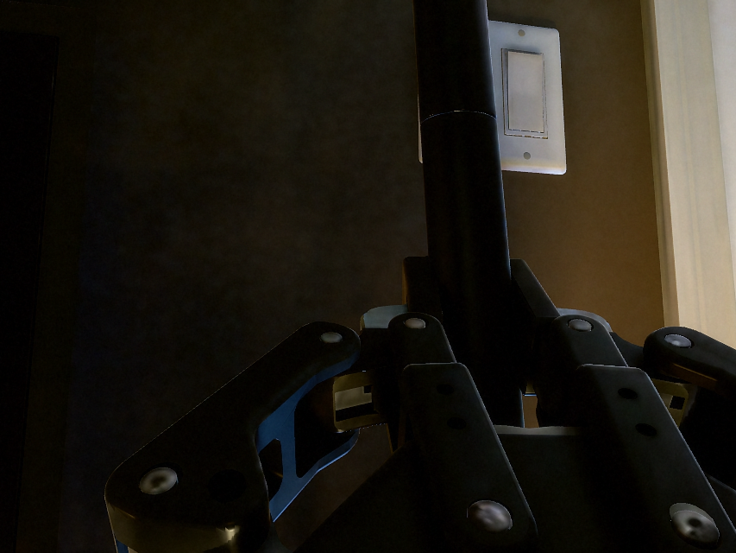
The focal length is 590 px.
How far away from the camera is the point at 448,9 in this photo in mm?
165

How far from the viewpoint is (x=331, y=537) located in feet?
0.26

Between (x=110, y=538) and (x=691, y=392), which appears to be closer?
(x=691, y=392)

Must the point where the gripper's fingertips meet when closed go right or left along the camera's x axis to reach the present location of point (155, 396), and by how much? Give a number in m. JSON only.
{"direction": "left", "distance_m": 0.155}

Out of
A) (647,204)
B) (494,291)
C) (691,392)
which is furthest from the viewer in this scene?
(647,204)

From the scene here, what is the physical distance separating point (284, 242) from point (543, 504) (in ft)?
1.03

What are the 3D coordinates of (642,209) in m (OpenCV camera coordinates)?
(0.206, -0.050, 0.451)

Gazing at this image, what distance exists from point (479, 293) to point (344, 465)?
10.01 inches

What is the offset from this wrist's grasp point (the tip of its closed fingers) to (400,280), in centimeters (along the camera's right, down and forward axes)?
(-0.5, -0.1, 22.6)

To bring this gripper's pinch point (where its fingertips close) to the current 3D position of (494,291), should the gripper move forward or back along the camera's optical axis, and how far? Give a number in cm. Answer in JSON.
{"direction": "back", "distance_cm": 2.3}

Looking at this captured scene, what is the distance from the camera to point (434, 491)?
0.08 metres

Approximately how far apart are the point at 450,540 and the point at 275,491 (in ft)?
0.15

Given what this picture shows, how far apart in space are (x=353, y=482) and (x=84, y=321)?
0.19m

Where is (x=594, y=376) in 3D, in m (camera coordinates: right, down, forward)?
(0.039, 0.017, 0.103)

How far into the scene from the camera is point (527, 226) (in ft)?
1.40

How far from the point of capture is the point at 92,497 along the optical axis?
0.34 meters

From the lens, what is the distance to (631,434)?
9.0 centimetres

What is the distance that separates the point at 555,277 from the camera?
42.6 centimetres

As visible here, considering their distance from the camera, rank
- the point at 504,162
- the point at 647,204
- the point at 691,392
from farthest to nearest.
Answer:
the point at 647,204 > the point at 504,162 > the point at 691,392

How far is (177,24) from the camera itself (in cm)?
39.0

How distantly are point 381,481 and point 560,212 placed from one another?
380mm

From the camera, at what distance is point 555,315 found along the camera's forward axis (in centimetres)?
13.7

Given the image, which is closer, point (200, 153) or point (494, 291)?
point (494, 291)

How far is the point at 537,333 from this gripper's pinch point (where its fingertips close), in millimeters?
39

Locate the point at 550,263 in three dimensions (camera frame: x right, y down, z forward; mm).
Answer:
(130, -10, 427)

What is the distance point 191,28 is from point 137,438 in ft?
0.87

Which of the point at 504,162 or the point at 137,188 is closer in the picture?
the point at 137,188
